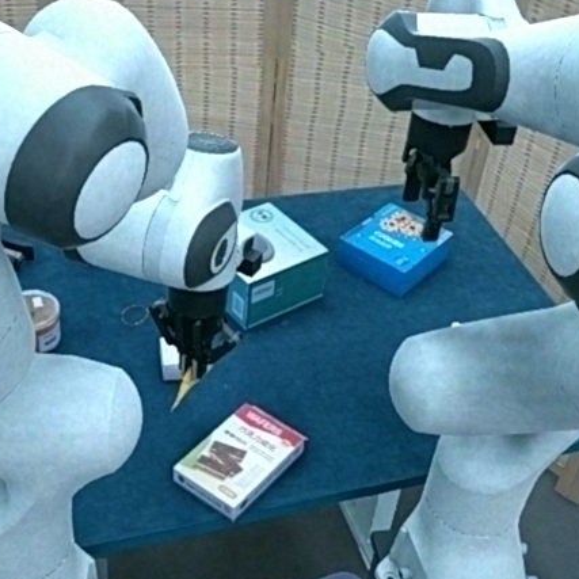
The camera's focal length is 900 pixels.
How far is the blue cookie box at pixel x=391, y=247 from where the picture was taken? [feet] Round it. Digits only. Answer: 5
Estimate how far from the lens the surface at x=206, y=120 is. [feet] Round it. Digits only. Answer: 7
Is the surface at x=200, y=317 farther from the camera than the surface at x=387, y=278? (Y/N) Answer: N
